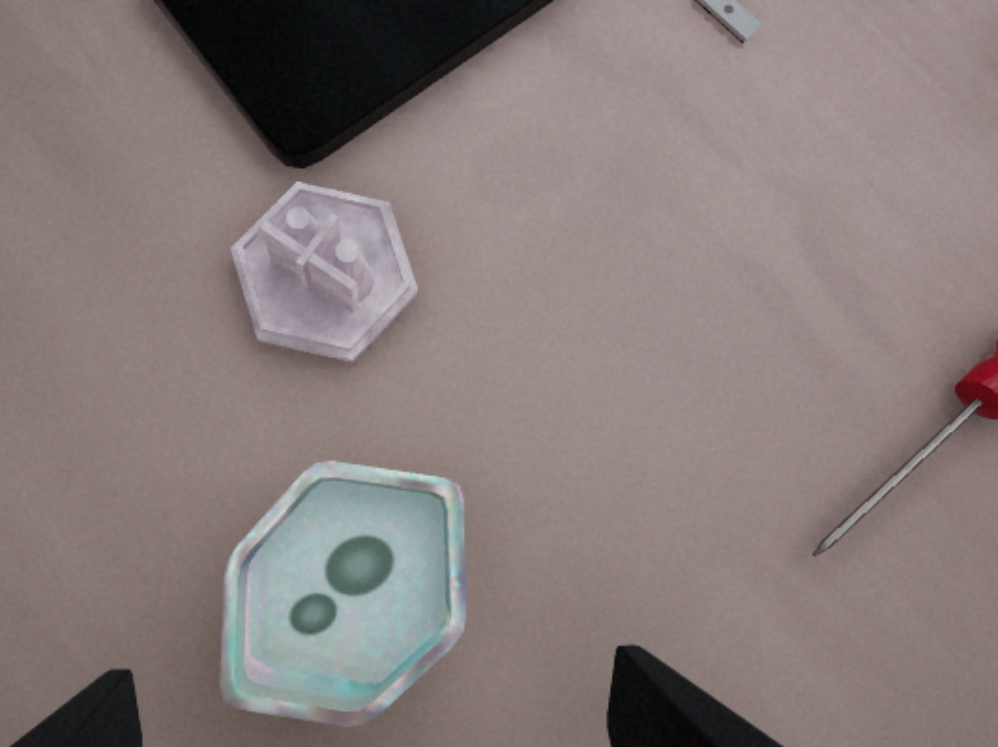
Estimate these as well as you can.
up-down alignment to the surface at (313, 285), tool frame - Up by 30 mm.
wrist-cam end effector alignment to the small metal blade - Right by 92 mm; up by 90 mm.
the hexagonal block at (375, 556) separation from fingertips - 32 mm.
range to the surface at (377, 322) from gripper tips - 97 mm.
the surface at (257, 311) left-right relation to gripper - Left.
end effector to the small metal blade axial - 142 mm.
